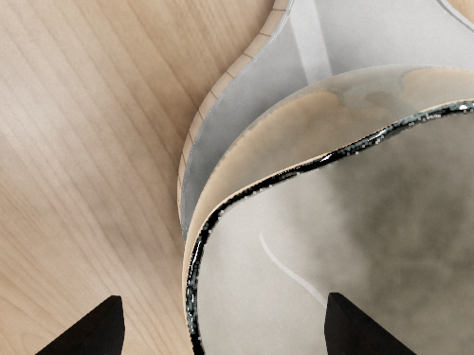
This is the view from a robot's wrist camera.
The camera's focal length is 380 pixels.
Tell me how far the end effector's fingertips are from the spot at column 276, row 245.
=> The gap is 2.7 inches.
From the fingertips, how far forward (along the gripper axis) is the spot at column 467, row 232?
=> 2.1 inches more.
Does the spot at column 467, row 232 lie on the left-hand or right-hand side of the gripper?
=> Looks like right.
